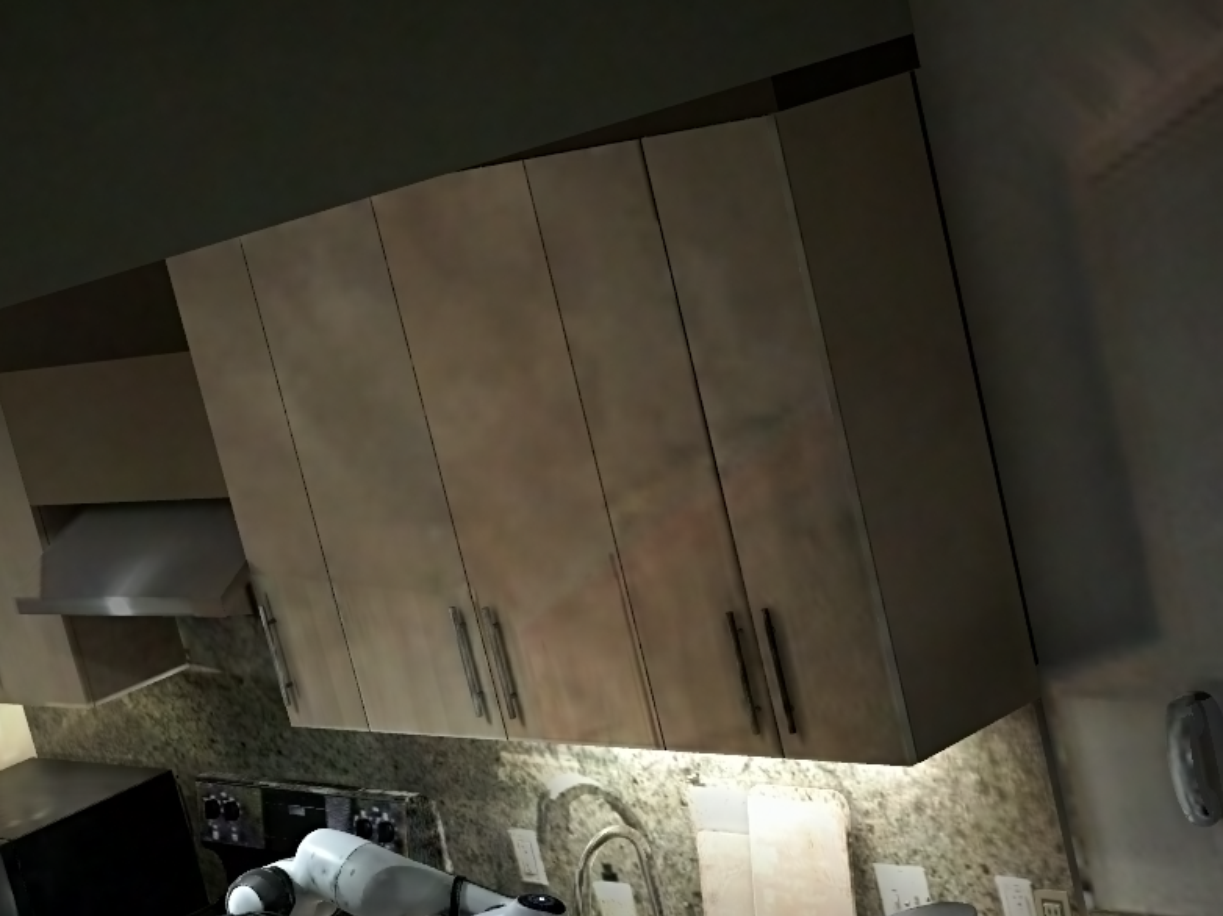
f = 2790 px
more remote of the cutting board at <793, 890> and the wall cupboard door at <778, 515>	The cutting board.
